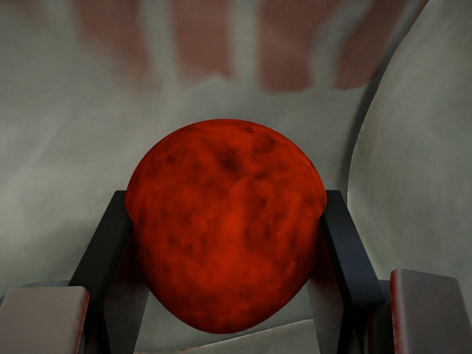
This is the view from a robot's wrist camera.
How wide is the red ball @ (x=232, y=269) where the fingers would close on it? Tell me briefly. A grasp on the red ball @ (x=232, y=269) requires a jaw opening of about 1.5 in.
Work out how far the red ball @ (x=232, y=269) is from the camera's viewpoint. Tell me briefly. From where the picture was taken, the red ball @ (x=232, y=269) is about 2.9 in away.
